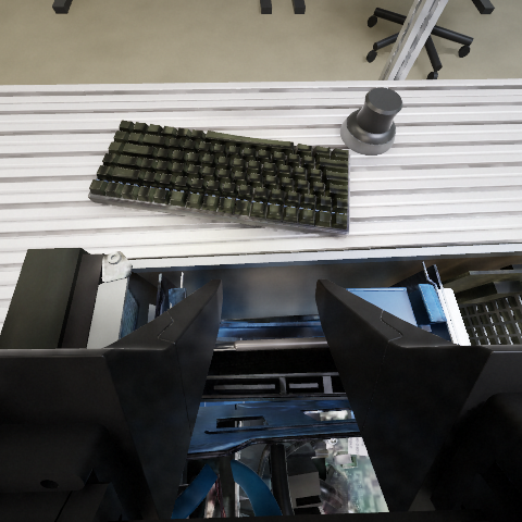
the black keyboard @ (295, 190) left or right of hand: Right
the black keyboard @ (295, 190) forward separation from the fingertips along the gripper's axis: 0.21 m
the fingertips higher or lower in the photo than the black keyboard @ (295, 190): Lower
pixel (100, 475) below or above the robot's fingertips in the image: Below
